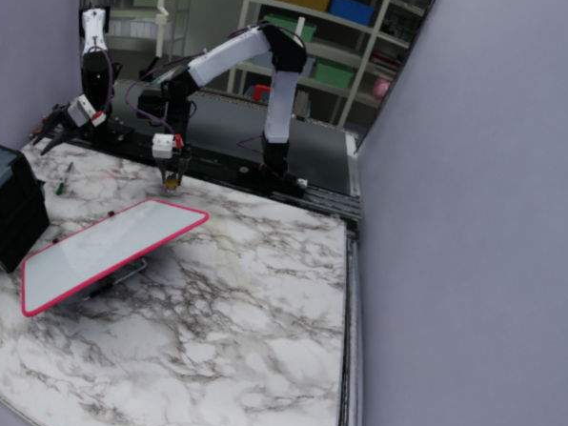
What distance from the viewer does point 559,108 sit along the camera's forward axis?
0.738 ft

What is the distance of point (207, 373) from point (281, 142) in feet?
1.825

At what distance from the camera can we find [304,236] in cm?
73.2

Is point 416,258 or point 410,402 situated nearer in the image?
point 410,402

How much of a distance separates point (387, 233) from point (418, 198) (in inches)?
5.23

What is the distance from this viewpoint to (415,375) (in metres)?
0.371

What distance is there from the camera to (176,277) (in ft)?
1.835

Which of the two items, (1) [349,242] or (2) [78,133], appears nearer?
(2) [78,133]

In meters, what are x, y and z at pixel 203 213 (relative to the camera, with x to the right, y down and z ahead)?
(-0.141, 0.002, 0.495)

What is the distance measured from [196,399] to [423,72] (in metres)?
0.918

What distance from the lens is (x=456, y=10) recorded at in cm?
52.5

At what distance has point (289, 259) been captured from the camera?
0.667m

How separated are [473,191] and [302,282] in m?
0.399

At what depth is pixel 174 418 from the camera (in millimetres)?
364

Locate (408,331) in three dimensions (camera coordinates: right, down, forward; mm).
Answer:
(216, 206, 444)

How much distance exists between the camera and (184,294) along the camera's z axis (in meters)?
0.538
